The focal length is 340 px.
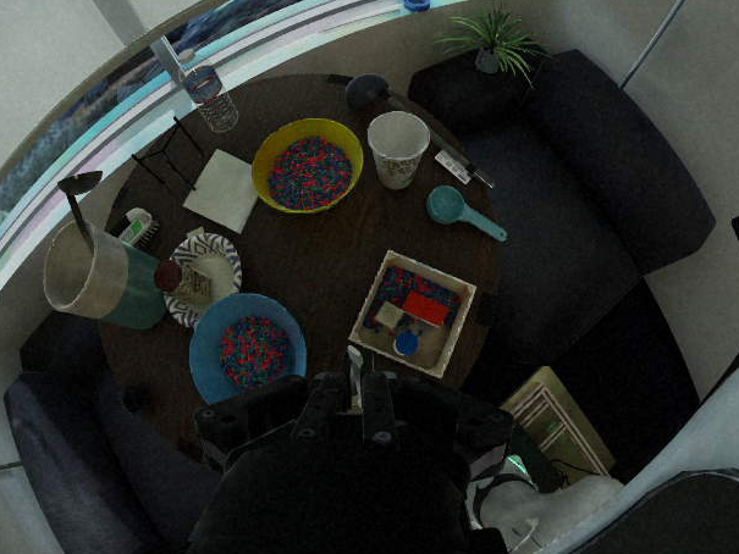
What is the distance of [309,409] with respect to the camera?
12.1cm

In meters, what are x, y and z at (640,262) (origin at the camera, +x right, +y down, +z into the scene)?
(1.127, -0.059, 1.096)

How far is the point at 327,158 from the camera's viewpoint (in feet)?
1.751

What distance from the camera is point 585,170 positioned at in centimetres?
114.8

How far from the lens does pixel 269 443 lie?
0.348 feet

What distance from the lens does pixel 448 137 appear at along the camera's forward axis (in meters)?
0.569

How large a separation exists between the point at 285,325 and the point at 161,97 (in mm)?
950

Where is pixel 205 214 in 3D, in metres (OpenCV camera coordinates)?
(-0.285, -0.109, 0.537)

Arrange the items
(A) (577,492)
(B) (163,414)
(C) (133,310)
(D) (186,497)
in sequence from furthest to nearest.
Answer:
(D) (186,497) > (B) (163,414) > (C) (133,310) > (A) (577,492)

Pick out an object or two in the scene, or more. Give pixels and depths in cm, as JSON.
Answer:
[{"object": "blue bowl", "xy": [202, 353], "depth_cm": 44.4}, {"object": "folded paper napkin", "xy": [224, 172], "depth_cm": 55.6}, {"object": "patterned paper cup", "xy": [407, 136], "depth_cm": 49.2}, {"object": "teal measuring scoop", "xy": [440, 200], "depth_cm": 53.0}, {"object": "water bottle", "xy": [200, 90], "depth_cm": 46.7}, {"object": "toy letter block", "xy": [387, 311], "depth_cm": 45.8}]

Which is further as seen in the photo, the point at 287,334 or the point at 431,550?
the point at 287,334

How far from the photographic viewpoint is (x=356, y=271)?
51.5 cm

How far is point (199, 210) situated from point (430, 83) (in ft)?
3.426

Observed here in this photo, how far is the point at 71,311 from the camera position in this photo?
1.083 feet

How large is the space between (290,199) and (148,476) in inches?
52.33

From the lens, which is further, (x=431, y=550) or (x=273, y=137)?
(x=273, y=137)

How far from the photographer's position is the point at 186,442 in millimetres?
455

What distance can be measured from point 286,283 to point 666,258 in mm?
1347
